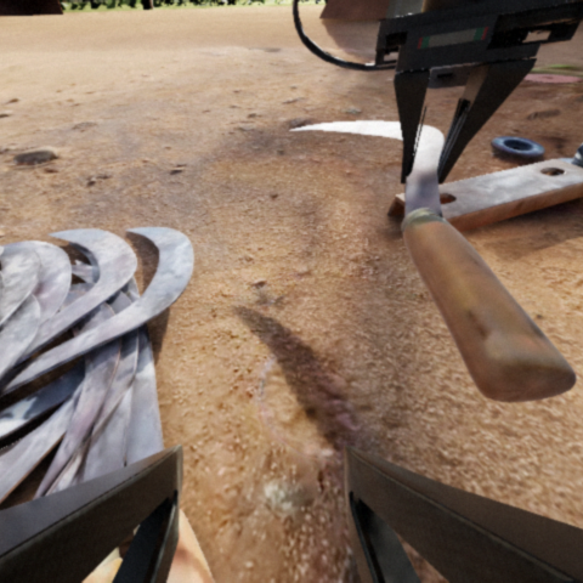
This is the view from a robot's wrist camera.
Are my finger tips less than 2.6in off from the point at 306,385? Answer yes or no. no
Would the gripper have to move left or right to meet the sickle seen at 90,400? Hmm, left.
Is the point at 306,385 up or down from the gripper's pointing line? It's down.
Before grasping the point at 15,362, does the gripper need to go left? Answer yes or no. yes
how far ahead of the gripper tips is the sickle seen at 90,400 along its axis Around 11.5cm forward.
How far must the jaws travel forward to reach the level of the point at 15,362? 12.6cm more.
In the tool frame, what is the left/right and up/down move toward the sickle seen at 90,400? You'd move 13.0cm left and 2.8cm down.
